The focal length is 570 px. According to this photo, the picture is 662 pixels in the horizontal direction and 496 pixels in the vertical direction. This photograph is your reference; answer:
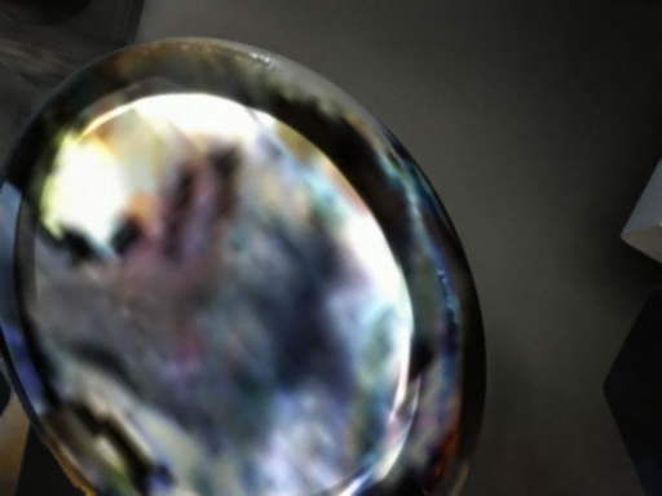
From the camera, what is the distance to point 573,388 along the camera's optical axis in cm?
12.2

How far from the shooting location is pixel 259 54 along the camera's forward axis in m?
0.070

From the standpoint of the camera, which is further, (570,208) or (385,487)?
(570,208)

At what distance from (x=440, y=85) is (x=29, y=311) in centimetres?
9.8

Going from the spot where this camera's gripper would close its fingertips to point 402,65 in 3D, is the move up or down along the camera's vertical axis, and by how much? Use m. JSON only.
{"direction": "up", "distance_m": 0.045}

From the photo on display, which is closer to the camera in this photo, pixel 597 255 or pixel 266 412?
pixel 266 412

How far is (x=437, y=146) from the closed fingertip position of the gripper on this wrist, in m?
0.055

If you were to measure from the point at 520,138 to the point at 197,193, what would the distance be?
8.8cm

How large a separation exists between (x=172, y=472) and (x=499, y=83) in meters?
0.107

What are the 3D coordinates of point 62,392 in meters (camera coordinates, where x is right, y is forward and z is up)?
(-0.029, 0.061, -0.015)

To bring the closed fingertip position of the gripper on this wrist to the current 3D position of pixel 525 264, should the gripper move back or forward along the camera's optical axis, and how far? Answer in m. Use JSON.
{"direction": "forward", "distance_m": 0.038}

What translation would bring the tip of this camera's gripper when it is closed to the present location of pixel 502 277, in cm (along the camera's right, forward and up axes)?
(4.1, 3.8, -0.3)

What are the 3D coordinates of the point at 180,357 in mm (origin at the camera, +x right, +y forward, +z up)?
(-16, 62, -12)

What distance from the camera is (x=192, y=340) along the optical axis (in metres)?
0.062

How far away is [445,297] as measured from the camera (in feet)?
0.211

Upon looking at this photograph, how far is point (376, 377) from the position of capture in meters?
0.062

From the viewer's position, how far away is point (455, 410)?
6.5 centimetres

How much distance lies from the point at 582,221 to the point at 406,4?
6.3 centimetres

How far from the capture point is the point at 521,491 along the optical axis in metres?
0.120

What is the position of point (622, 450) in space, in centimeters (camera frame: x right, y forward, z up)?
(6.2, 12.1, -4.3)

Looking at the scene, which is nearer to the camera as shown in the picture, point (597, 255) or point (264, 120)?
point (264, 120)

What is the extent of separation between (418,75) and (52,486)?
117 millimetres

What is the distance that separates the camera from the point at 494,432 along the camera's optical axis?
0.397 feet

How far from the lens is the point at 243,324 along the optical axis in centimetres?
6.2
